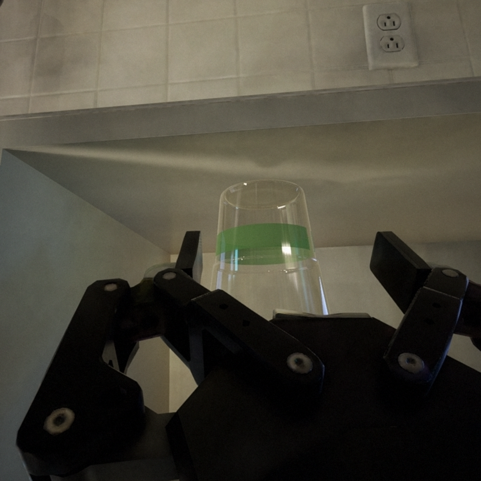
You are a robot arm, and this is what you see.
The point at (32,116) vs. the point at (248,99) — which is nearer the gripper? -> point at (248,99)
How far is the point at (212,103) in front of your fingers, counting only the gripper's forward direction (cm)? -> 1.0
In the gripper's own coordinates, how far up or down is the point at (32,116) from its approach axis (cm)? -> up: 5.9
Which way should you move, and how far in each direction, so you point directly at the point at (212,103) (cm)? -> left: 3.6, then up: 6.5
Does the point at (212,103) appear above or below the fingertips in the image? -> above
